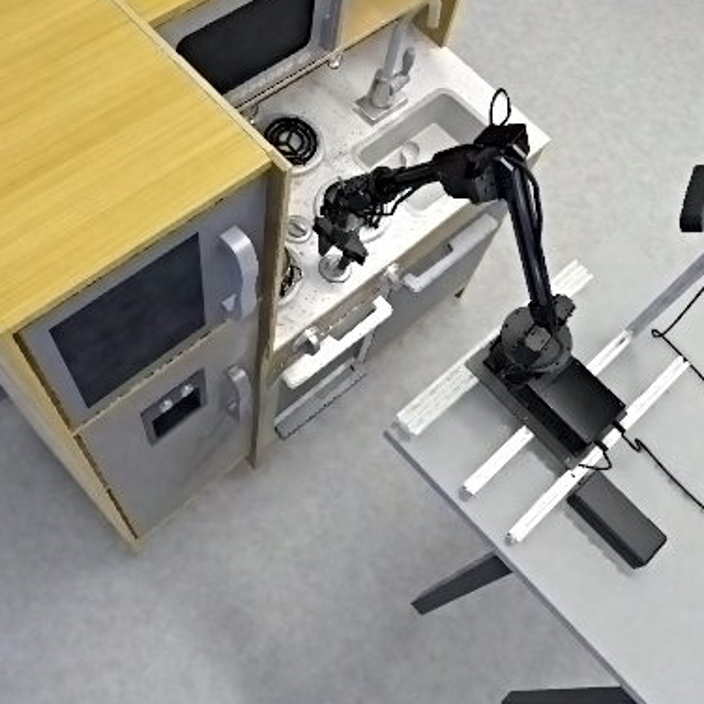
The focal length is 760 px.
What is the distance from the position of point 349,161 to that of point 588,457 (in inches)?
25.53

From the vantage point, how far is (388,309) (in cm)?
138.3

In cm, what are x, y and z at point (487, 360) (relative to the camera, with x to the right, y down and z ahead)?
(19.3, 1.3, 108.6)

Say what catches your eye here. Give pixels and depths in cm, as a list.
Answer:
- oven door (293,401): 156.3 cm
- microwave door (257,25): 96.6 cm
- cabinet door (440,270): 143.5 cm
- freezer door (88,326): 74.5 cm
- gray fridge door (128,448): 107.2 cm

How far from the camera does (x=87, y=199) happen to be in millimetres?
715

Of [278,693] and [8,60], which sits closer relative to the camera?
[8,60]

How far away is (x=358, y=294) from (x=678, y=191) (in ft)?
4.512

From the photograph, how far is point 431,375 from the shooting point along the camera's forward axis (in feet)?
6.123

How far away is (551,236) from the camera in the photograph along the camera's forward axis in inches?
82.49

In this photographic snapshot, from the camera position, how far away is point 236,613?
157.0cm

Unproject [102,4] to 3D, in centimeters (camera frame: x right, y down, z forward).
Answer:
(-26.4, -36.6, 81.8)

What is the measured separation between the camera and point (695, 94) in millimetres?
2406

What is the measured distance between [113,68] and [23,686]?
1222 mm

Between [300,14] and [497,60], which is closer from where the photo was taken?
[300,14]

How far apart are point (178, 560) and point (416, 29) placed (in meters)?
1.180

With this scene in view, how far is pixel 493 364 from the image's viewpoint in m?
1.084

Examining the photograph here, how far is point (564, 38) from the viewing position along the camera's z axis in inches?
95.60
